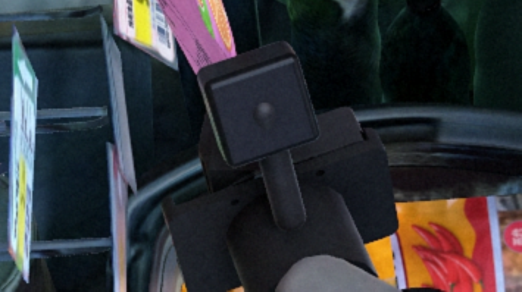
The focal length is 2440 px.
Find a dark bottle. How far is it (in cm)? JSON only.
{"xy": [435, 41], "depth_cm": 169.2}
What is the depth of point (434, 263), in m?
1.399
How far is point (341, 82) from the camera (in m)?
1.780
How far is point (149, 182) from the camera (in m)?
1.413
